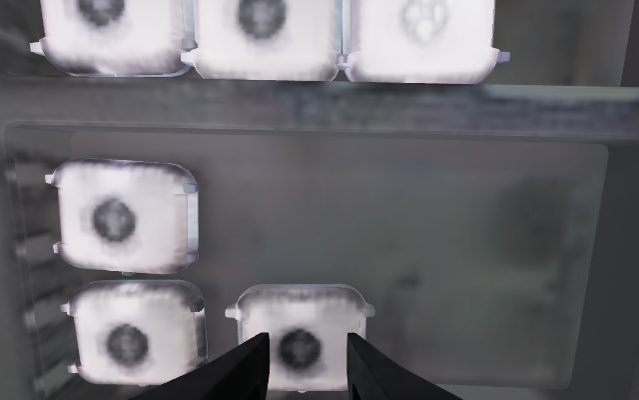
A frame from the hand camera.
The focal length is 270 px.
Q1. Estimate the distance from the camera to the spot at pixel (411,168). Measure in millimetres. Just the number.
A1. 93

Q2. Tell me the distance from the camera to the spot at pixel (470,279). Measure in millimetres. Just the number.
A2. 98

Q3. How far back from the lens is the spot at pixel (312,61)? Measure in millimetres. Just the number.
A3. 78

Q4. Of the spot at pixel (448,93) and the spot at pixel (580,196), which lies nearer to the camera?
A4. spot at pixel (448,93)

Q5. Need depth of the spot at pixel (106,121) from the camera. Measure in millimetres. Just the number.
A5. 74

